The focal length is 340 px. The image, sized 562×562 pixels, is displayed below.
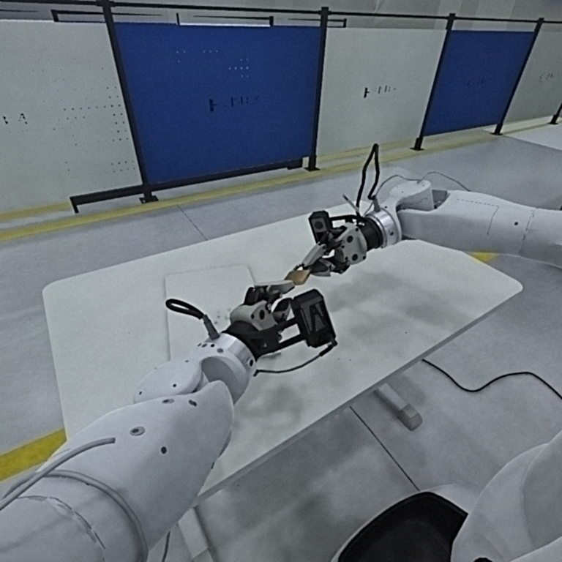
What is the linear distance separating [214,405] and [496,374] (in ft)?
4.706

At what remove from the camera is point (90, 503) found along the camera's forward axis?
0.613ft

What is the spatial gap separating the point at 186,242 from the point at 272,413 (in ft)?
5.640

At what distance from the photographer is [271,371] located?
1.437 ft

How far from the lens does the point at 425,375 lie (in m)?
1.370

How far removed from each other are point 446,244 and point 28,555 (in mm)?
646

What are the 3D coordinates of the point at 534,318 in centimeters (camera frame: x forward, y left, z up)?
(165.4, -122.3, -18.2)

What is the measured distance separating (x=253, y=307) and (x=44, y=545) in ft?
1.063

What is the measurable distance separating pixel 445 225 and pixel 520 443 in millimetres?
1005

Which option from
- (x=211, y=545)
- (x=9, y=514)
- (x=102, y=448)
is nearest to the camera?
(x=9, y=514)

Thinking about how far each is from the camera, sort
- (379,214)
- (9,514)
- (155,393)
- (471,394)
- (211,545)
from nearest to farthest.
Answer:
1. (9,514)
2. (155,393)
3. (379,214)
4. (211,545)
5. (471,394)

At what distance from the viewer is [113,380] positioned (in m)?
0.597

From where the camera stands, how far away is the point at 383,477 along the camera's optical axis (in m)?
1.062

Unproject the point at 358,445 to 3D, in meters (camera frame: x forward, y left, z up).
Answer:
(1.140, -0.257, -0.546)

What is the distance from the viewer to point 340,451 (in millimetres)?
1123

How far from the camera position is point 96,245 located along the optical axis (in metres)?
2.060

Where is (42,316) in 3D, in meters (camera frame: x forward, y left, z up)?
(1.574, 1.093, -0.163)

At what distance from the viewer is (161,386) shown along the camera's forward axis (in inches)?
13.27

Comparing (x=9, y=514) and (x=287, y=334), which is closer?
(x=9, y=514)

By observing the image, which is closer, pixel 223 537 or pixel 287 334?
pixel 287 334

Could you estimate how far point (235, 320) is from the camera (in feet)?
1.526

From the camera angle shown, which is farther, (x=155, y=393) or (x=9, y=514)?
(x=155, y=393)

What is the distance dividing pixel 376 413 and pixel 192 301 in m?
0.840
